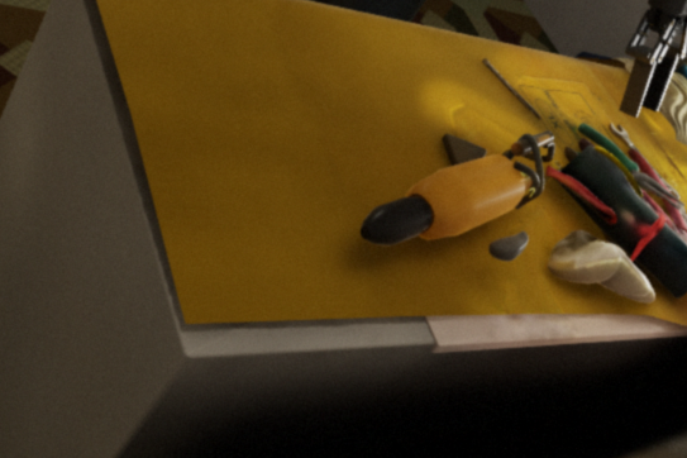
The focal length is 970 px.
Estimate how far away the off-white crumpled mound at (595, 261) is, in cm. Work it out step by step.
Physical span ≈ 10.9 cm
Edge pixels: (553, 249), (645, 276)
Span in the image = √((645 − 553)² + (276 − 249)²) = 96 px
Distance = focal length × physical span ÷ span in the image = 970 × 10.9 ÷ 96 = 110.1 cm
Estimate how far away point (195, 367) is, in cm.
77.2
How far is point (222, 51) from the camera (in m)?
1.03
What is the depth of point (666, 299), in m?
1.17
